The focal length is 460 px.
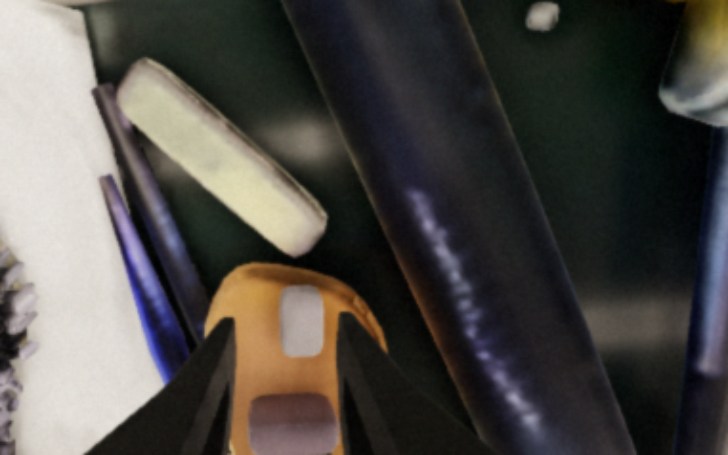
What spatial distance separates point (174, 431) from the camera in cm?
6.4

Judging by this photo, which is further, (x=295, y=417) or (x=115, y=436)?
(x=295, y=417)

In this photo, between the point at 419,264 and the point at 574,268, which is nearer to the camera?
the point at 419,264

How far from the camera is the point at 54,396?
0.138 m

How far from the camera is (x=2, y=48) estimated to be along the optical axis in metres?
0.111

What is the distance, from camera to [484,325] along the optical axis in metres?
0.118

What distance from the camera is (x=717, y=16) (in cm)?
12.4

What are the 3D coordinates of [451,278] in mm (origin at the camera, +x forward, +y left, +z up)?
(116, -19, -12)

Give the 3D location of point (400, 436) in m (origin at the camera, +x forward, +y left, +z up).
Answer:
(0.065, -0.004, -0.028)

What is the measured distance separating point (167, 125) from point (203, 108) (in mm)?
12

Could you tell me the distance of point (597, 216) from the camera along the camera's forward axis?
0.519 feet

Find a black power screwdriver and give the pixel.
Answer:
(411, 153)

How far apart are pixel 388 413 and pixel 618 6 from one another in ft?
0.436

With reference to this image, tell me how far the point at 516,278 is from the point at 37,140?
5.31 inches

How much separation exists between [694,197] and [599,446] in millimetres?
82

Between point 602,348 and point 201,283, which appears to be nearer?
point 201,283

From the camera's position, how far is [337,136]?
5.46 inches

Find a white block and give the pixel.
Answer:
(297, 226)

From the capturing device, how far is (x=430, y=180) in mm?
107
